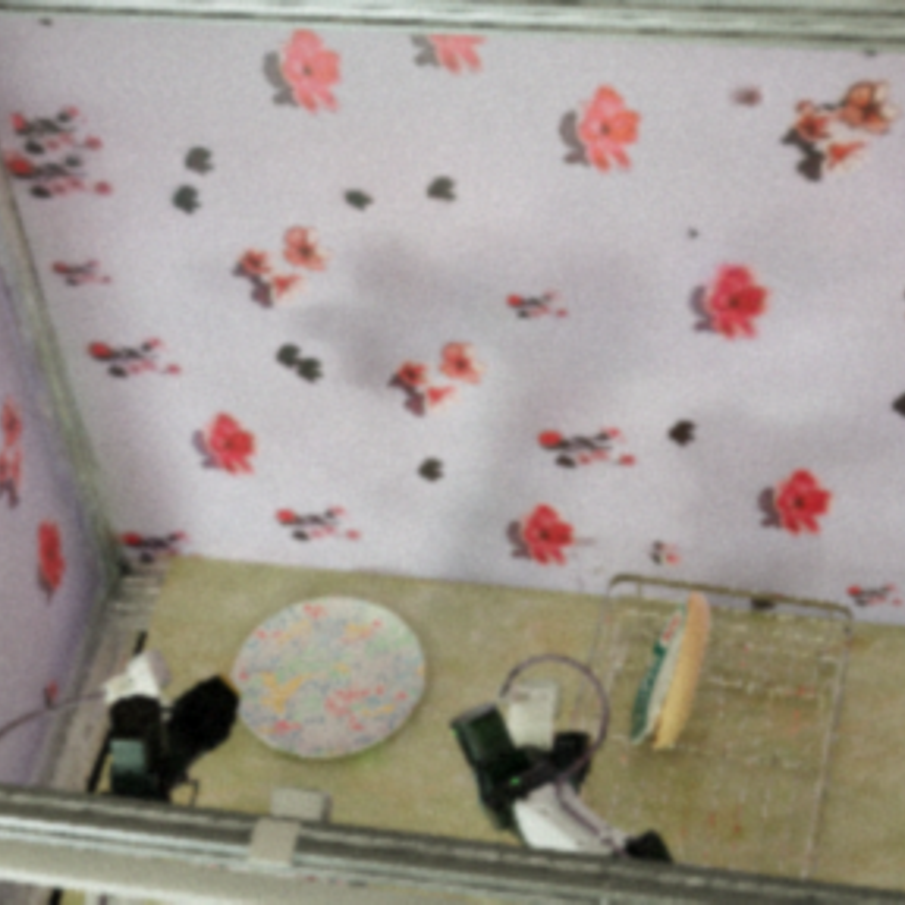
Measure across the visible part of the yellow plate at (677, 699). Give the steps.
Actual span ≈ 17.8 cm
Edge pixels: (667, 744), (703, 598)
Span in pixels = √((703 − 667)² + (744 − 598)²) = 150 px
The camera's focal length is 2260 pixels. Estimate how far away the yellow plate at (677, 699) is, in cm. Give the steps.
Depth = focal length × actual span ÷ span in pixels = 2260 × 17.8 ÷ 150 = 268.2 cm
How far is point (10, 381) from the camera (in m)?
2.765
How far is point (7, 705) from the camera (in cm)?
284.2
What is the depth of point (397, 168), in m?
2.492
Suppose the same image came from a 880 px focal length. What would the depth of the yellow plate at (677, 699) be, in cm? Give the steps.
Depth = focal length × actual span ÷ span in pixels = 880 × 17.8 ÷ 150 = 104.4 cm
